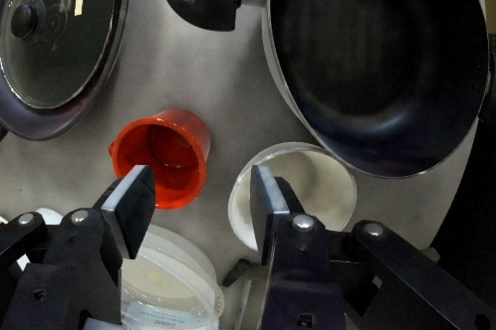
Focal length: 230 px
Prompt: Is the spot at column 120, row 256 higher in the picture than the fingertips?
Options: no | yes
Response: no

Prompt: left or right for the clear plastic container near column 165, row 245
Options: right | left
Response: left

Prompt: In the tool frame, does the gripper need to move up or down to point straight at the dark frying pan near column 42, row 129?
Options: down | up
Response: down

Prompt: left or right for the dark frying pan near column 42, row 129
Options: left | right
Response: left

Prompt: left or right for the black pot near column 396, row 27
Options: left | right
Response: right

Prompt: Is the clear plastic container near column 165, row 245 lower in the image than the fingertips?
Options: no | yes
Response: yes

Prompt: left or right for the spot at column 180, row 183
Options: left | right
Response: left

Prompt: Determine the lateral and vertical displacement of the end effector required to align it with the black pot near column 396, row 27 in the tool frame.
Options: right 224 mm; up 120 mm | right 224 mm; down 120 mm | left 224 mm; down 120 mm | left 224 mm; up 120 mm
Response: right 224 mm; up 120 mm

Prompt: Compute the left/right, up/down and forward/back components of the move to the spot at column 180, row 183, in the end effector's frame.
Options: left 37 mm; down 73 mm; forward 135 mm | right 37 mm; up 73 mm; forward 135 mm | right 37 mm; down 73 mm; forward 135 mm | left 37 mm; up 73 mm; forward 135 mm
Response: left 37 mm; down 73 mm; forward 135 mm

